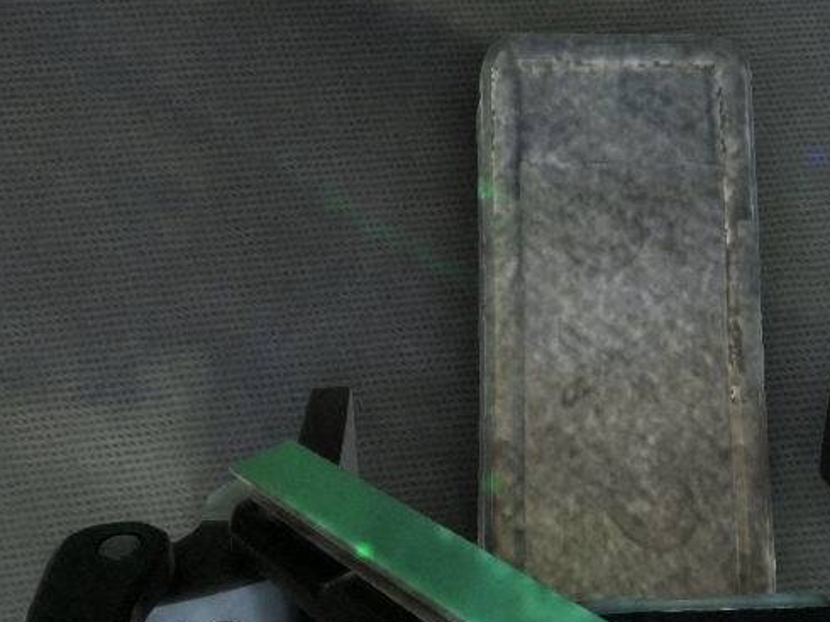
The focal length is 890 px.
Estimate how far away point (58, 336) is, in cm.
18.5
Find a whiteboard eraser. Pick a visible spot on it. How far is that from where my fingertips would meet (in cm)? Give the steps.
Where the fingertips would meet: pixel (579, 397), depth: about 17.3 cm
Whiteboard eraser: pixel (586, 192), depth: about 16.4 cm
Ahead = object depth - fingertip depth = 16.4 - 17.3 = -0.9 cm
Right of the fingertips: about 0.0 cm
Down from the fingertips: about -3.8 cm
Straight-line distance = sqrt(ahead^2 + right^2 + down^2) = sqrt((-0.9)^2 + 0.0^2 + (-3.8)^2) = 3.9 cm
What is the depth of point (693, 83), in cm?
16.7
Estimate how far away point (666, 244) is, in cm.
16.3
